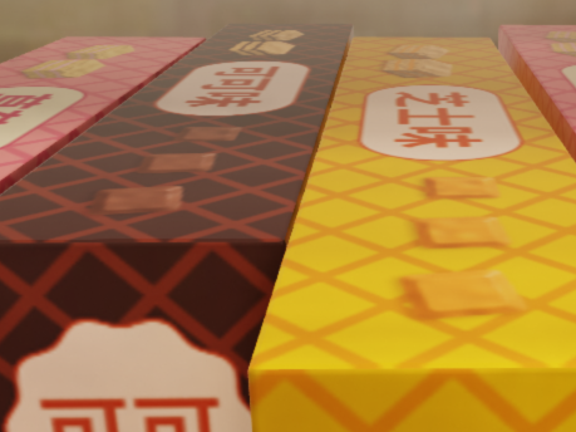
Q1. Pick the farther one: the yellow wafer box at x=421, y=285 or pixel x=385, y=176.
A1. Pixel x=385, y=176

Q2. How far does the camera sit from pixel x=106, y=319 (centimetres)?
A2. 11.0 cm

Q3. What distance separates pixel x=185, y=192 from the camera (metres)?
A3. 0.123 m

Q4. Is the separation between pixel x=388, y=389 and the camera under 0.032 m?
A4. No

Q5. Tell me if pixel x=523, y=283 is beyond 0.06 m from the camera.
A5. Yes

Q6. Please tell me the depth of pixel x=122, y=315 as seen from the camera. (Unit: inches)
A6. 4.3 in

